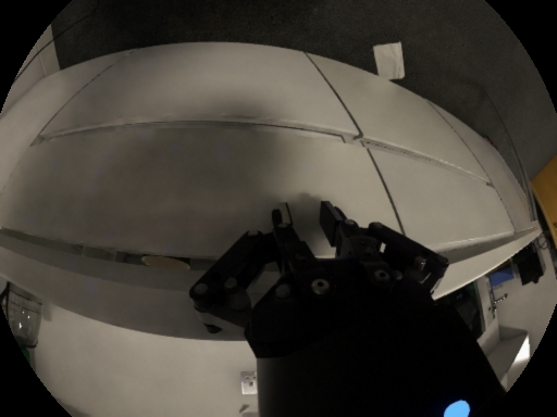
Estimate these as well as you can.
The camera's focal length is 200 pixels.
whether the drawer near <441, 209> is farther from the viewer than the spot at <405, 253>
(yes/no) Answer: yes
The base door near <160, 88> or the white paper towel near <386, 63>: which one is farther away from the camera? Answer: The white paper towel, I'd say.
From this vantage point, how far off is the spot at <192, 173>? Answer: 183 mm from the camera.
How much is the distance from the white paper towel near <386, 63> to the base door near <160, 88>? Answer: About 926 mm.
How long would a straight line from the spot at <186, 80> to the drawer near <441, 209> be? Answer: It's about 479 mm.
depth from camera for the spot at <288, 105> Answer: About 288 mm from the camera.
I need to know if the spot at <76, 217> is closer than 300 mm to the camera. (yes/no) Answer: yes
